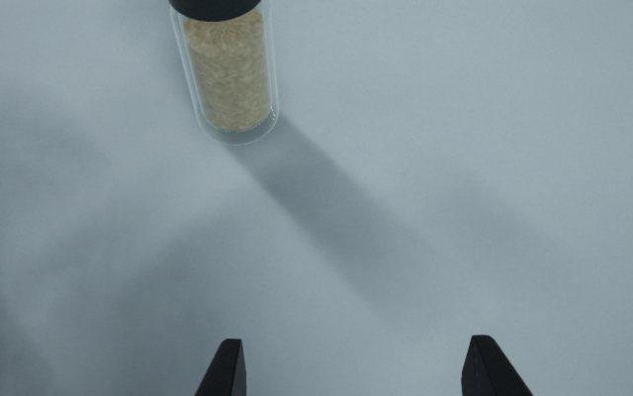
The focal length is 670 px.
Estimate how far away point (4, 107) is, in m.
0.319
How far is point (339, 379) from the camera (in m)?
0.253
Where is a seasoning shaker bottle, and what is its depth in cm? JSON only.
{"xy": [221, 61], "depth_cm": 25.6}
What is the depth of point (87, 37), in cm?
34.2
